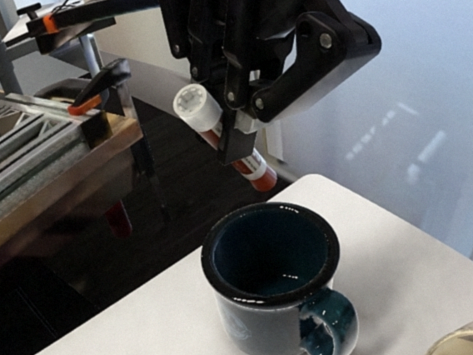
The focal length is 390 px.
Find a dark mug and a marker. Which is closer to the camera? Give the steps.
Dark mug: at (264, 281), depth ≈ 35.8 cm
Marker: at (196, 101), depth ≈ 18.7 cm
Comparison: 18.7 < 35.8
Closer: marker
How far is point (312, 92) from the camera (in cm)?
14.3
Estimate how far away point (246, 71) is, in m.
0.163
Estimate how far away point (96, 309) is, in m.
1.067
